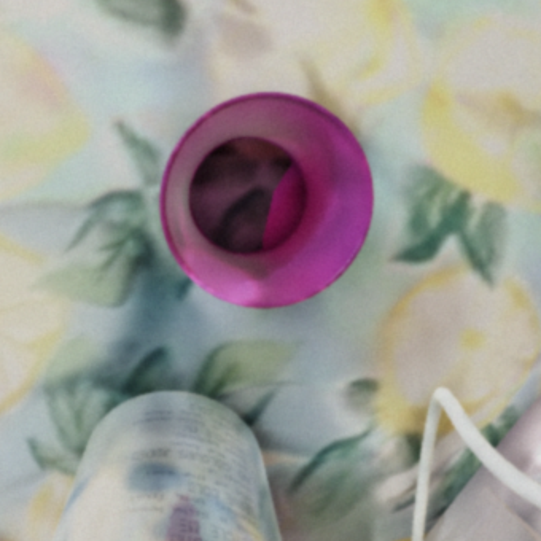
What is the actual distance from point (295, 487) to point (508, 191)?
14.1 cm

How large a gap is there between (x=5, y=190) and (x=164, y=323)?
72 mm

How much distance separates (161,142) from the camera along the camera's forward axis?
16.8 centimetres

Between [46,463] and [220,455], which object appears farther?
[46,463]

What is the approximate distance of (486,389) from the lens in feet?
0.664

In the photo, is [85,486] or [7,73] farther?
[7,73]

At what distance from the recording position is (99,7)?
15.8 centimetres

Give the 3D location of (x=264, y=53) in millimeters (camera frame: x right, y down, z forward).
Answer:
(-1, -72, 168)

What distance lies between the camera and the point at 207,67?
0.546 ft

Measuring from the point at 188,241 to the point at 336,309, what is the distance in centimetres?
6.5

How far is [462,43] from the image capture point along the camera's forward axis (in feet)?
0.581

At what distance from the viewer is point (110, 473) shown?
0.125 m

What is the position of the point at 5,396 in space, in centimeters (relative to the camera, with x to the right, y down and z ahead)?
(-9.8, 4.6, 17.6)

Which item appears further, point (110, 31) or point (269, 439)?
point (269, 439)

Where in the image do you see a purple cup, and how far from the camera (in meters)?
(322,171), 0.157 meters

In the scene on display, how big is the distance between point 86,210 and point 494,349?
0.161 metres

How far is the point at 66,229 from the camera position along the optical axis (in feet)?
0.557

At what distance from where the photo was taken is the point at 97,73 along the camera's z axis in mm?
162
